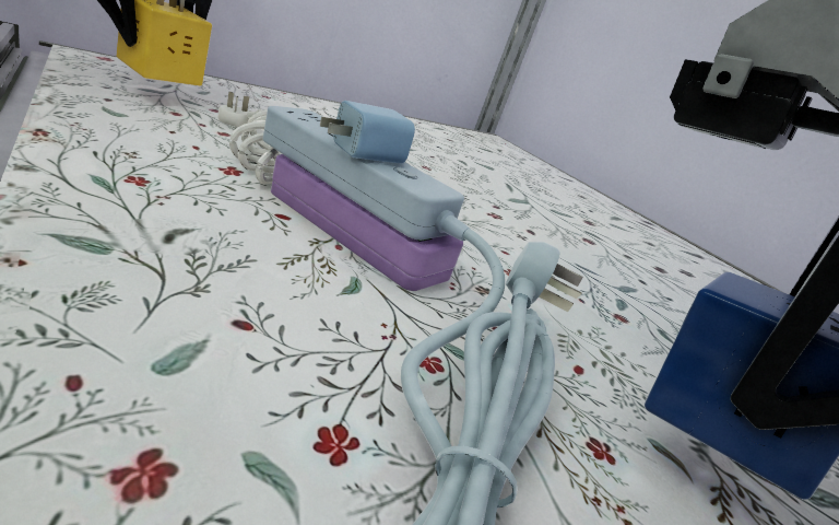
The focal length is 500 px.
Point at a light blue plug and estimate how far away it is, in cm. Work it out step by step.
Position in the image: (375, 129)
Edges: (320, 122), (412, 141)
Size in pixels = √((412 - 320)² + (141 - 122)²) = 94 px
Real size ≈ 6.0 cm
Depth = focal length × real size / size in pixels = 500 × 6.0 / 94 = 31.9 cm
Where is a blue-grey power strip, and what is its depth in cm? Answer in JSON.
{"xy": [415, 206], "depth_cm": 29.2}
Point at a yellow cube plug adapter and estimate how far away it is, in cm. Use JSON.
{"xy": [164, 42], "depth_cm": 45.9}
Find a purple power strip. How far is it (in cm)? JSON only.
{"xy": [400, 266], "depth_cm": 30.6}
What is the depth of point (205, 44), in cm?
48.8
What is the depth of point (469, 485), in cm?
15.3
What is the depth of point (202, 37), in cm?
48.2
